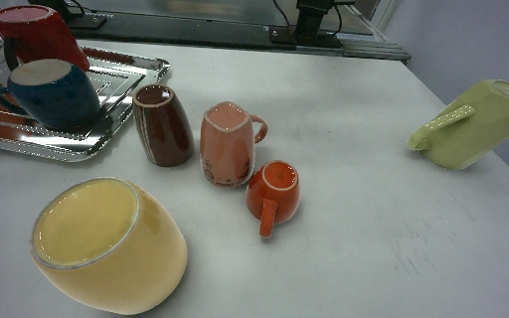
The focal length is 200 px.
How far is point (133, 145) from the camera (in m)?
0.28
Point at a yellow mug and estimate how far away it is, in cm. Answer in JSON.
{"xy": [132, 256], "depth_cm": 11.9}
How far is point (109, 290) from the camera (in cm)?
12.0
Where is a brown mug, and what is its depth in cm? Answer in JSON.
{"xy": [153, 103], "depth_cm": 20.9}
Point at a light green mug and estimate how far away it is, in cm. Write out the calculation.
Position in the image: (463, 135)
Endpoints: (450, 104), (488, 151)
Size in the image = √((488 - 450)² + (151 - 104)²) = 60 px
Physical size ≈ 8.2 cm
Depth = focal length · physical size / size in the image = 200 · 8.2 / 60 = 27.3 cm
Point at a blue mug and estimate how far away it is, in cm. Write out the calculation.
Position in the image: (42, 98)
Endpoints: (40, 122), (65, 60)
Size in the image = √((65 - 40)² + (122 - 60)²) = 67 px
Physical size ≈ 8.9 cm
Depth = focal length · physical size / size in the image = 200 · 8.9 / 67 = 26.6 cm
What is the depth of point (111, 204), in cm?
12.6
